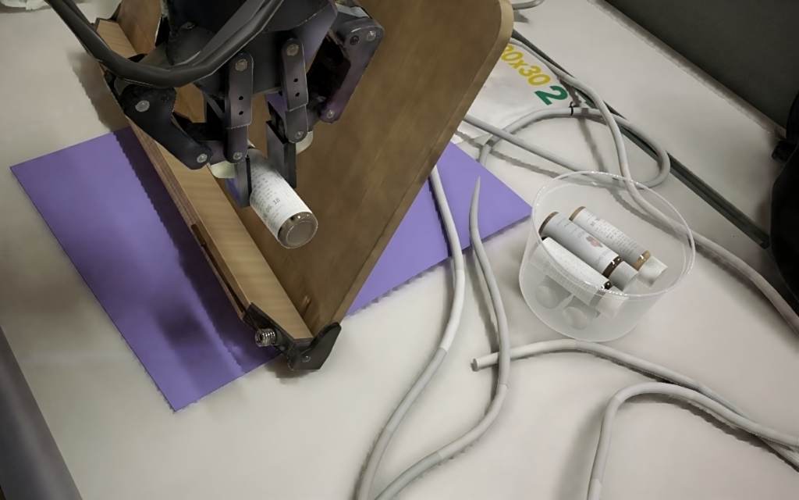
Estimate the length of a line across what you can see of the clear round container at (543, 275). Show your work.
Actual size ≈ 12.9 cm
Edges: (592, 341), (624, 177)
Apparent size = sqrt((624 - 592)^2 + (341 - 177)^2) = 167 px
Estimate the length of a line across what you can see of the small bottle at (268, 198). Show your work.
Actual size ≈ 2.3 cm
Edges: (254, 210), (287, 183)
Apparent size = sqrt((287 - 254)^2 + (210 - 183)^2) = 43 px
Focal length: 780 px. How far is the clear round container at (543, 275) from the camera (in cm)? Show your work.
Distance from the camera = focal length * actual size / apparent size = 780 * 12.9 / 167 = 60.3 cm
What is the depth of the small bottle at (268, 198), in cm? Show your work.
Distance from the camera = focal length * actual size / apparent size = 780 * 2.3 / 43 = 41.7 cm
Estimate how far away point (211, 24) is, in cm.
31.6
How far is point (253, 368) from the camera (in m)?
0.514
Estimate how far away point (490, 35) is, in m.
0.392
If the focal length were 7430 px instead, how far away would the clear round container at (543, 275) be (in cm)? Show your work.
Distance from the camera = focal length * actual size / apparent size = 7430 * 12.9 / 167 = 573.9 cm
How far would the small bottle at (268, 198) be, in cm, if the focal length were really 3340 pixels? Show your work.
Distance from the camera = focal length * actual size / apparent size = 3340 * 2.3 / 43 = 178.7 cm
